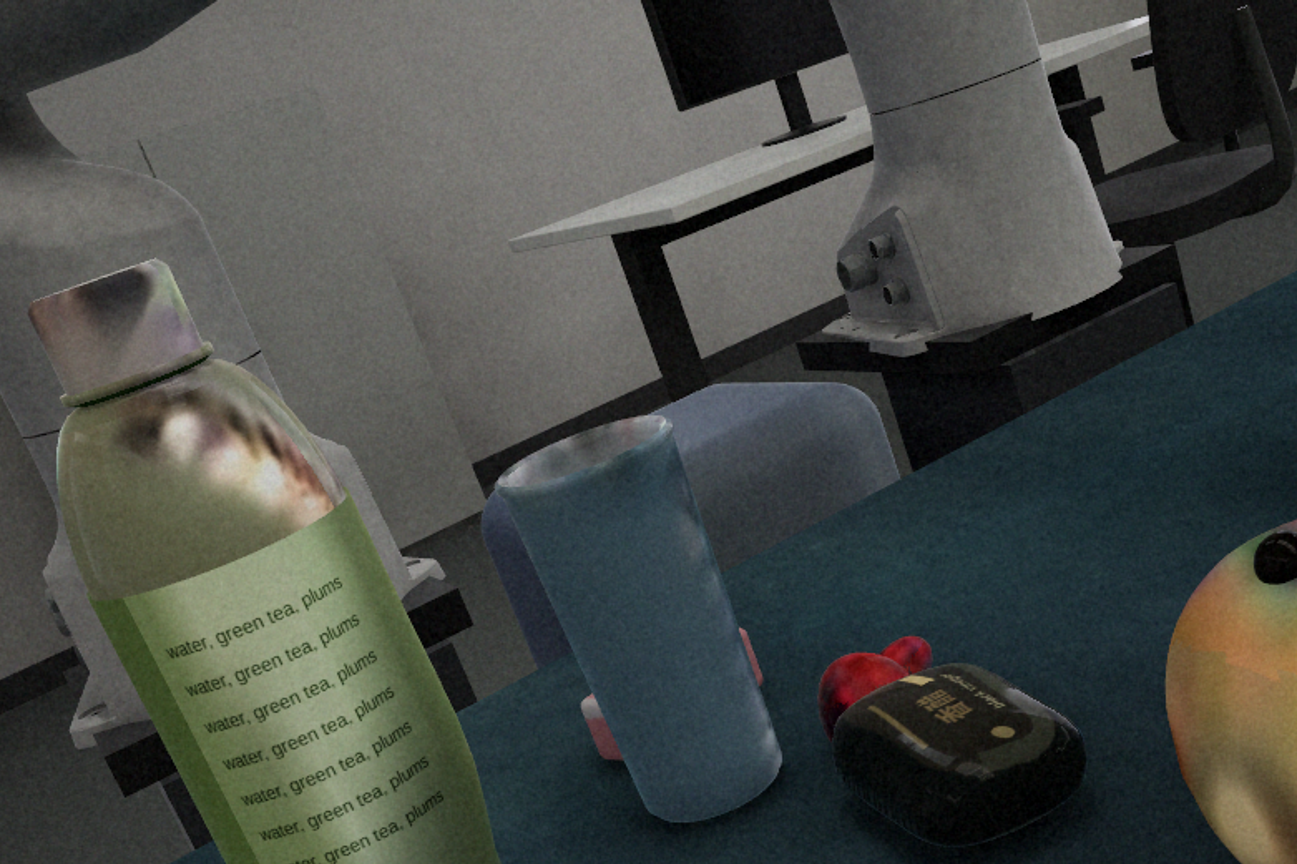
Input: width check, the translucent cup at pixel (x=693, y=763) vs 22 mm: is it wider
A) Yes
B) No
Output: A
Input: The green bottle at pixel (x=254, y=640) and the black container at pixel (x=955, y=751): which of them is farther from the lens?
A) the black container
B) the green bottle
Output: A
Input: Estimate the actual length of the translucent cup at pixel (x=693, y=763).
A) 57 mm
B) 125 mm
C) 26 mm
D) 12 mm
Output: B
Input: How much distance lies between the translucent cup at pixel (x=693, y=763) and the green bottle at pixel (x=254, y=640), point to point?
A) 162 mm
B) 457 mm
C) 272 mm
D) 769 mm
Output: A
